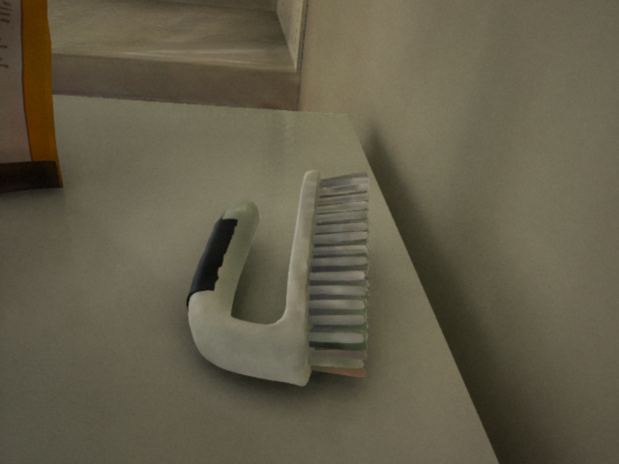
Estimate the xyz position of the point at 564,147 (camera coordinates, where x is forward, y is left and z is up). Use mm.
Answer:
(185, -85, 28)

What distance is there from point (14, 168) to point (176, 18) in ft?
3.17

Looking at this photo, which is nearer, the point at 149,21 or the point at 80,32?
the point at 80,32

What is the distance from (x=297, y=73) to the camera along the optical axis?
0.88 m

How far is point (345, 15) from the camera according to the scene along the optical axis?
55.1cm

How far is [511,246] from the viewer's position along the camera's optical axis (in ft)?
0.71

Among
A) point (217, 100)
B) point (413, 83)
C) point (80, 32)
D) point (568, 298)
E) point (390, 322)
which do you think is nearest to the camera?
point (568, 298)

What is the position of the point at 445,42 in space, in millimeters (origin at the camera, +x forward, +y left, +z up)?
(291, -72, 100)

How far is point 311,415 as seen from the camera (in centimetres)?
18.1

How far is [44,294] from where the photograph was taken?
21.8 centimetres

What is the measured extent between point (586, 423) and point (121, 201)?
0.23 m

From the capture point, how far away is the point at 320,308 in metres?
0.19

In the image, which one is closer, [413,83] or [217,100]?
[413,83]

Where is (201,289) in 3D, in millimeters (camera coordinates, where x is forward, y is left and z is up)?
(198, 39, -21)

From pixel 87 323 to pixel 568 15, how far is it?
7.93 inches

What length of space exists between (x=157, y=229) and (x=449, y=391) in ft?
0.50

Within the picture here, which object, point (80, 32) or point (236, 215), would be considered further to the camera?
point (80, 32)

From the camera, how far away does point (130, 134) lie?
0.36 metres

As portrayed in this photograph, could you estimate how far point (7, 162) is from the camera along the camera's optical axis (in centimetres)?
27.3

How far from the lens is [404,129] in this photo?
13.91 inches

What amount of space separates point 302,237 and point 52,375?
0.318 ft

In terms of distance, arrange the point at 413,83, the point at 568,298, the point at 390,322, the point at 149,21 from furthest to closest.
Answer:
the point at 149,21 → the point at 413,83 → the point at 390,322 → the point at 568,298

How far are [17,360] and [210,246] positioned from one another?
3.06 inches
